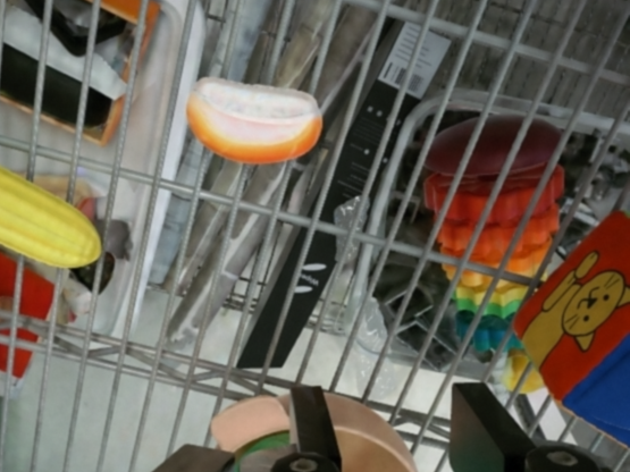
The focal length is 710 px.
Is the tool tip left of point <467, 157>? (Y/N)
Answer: Y.
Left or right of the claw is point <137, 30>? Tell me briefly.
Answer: To center on point <137, 30>, the arm must translate left.
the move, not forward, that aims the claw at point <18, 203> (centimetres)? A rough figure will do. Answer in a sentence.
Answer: Getting the TCP in line with point <18, 203> takes 14 cm to the left and 3 cm up.
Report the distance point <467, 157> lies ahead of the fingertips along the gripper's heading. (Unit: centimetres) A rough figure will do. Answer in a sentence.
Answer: Looking down the gripper's axis, the fingertips are behind point <467, 157> by 19 cm.
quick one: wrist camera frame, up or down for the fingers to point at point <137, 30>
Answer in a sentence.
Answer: For pointing at point <137, 30>, the required shift in the wrist image is up.
